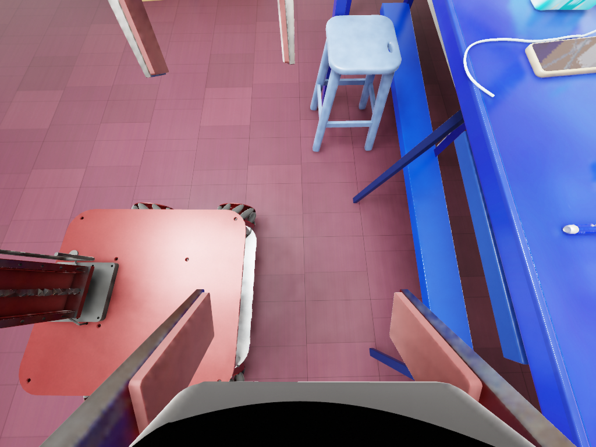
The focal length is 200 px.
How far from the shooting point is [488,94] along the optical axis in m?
0.358

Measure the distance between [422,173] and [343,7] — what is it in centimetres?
78.0

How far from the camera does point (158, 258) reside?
65.7 cm

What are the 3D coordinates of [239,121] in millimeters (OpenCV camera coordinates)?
(-352, -612, 1228)

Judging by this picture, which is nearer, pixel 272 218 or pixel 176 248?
pixel 176 248

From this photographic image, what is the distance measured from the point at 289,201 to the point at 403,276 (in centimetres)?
66.8

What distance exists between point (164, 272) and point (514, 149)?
87.7cm

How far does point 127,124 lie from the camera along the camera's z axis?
1.222 m

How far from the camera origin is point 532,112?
348mm

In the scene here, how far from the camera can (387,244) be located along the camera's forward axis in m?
1.012

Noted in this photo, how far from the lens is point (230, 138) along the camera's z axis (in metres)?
1.193

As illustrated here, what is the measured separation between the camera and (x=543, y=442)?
0.039m

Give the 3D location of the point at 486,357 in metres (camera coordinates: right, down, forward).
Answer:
(0.803, 0.572, 0.870)

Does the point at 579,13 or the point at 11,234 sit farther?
the point at 11,234

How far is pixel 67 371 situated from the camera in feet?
1.859

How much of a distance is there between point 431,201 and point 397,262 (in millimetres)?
334

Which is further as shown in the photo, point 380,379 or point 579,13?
point 380,379

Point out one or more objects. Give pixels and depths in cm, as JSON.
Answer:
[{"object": "phone", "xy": [557, 58], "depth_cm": 37.0}, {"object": "blue pen light", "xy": [570, 230], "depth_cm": 28.0}, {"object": "white charging cable", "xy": [532, 41], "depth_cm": 39.4}, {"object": "light blue stool", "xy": [347, 47], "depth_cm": 77.0}]
